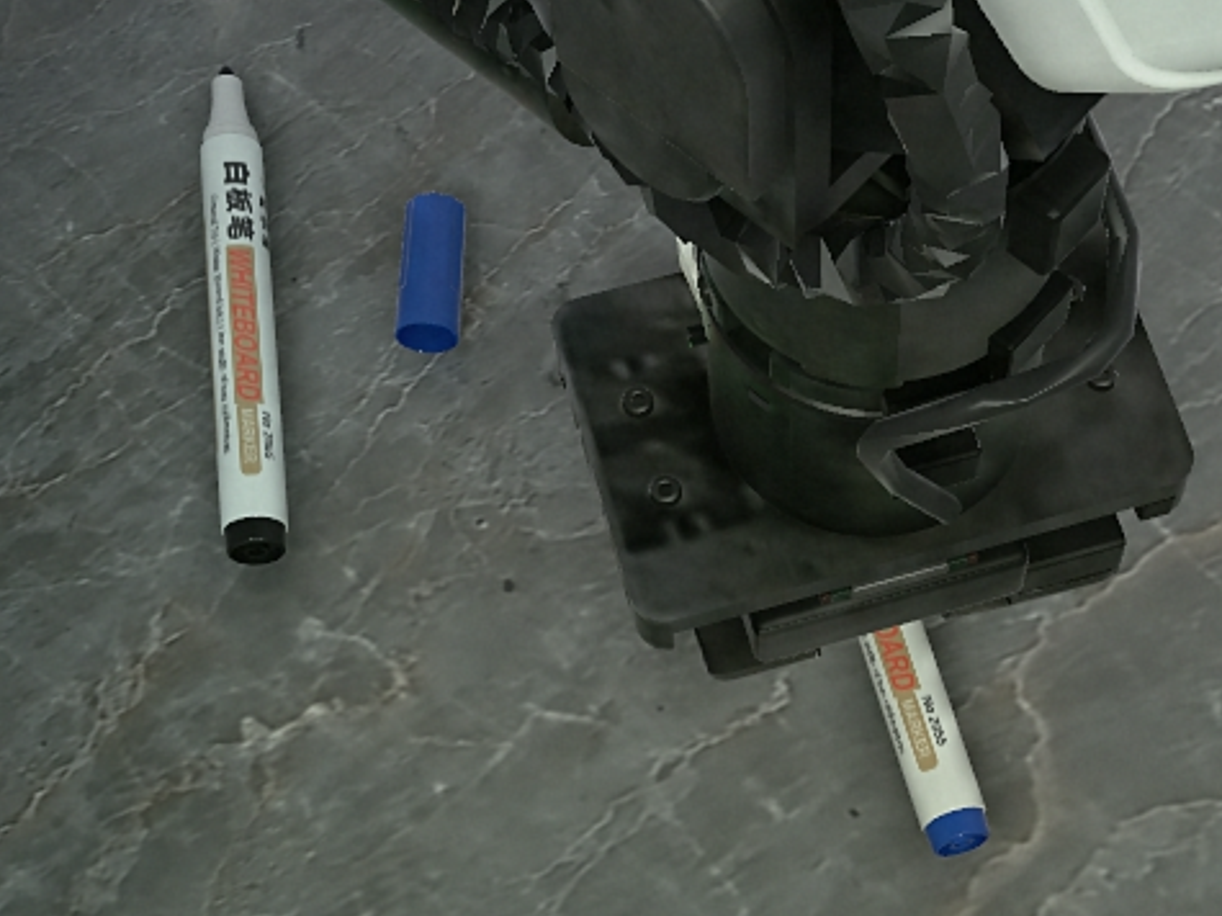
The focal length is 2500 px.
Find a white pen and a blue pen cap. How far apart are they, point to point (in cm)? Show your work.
White pen: pixel (927, 780), depth ≈ 51.3 cm
Blue pen cap: pixel (433, 304), depth ≈ 55.3 cm
Gap across the image ≈ 15.0 cm
Depth gap = 55.3 − 51.3 = 4.0 cm
Straight-line distance = √(gap across the image² + depth gap²) = √(15.0² + 4.0²) = 15.5 cm
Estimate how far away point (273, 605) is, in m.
0.537
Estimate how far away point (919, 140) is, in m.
0.259
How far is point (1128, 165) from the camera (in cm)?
59.2
